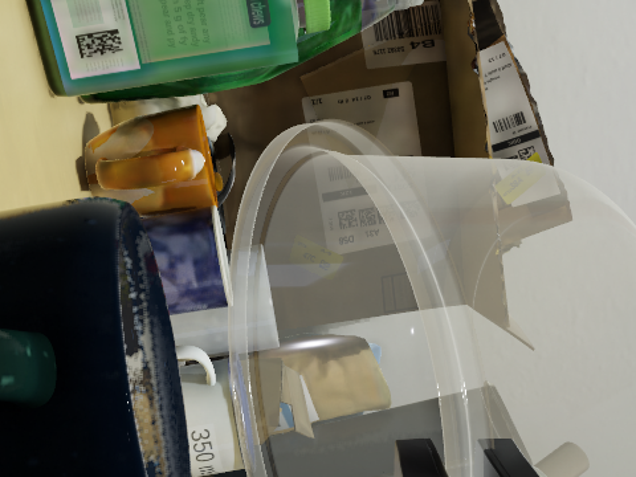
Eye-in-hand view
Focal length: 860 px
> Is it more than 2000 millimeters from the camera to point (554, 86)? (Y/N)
N
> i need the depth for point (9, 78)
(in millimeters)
About 480 millimeters
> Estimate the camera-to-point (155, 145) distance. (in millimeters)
About 641 millimeters
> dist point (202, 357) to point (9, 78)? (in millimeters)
About 275 millimeters
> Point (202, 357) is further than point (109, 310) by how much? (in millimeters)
About 489 millimeters
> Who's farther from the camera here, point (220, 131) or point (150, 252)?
Point (220, 131)
